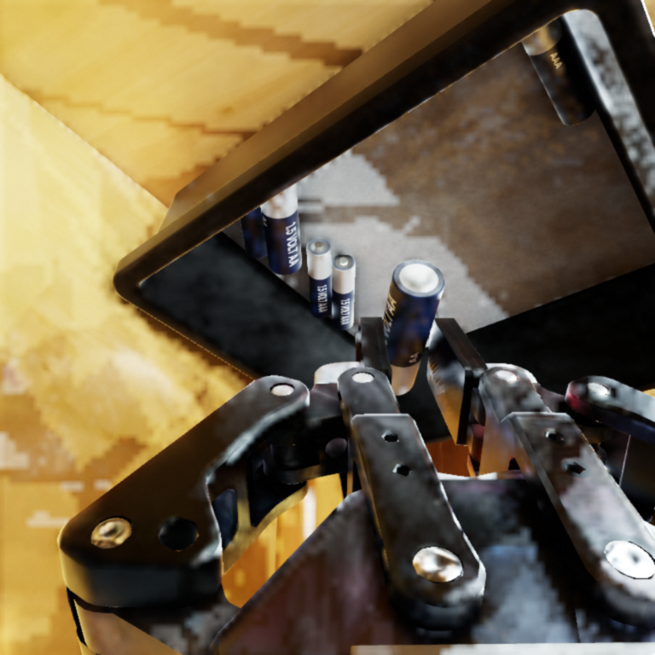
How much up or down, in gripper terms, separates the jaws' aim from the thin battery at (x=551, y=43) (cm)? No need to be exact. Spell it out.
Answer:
Up nine centimetres.
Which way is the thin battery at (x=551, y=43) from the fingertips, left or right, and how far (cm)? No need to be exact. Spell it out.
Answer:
Right four centimetres.
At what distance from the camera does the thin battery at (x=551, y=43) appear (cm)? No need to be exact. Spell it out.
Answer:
Fifteen centimetres.
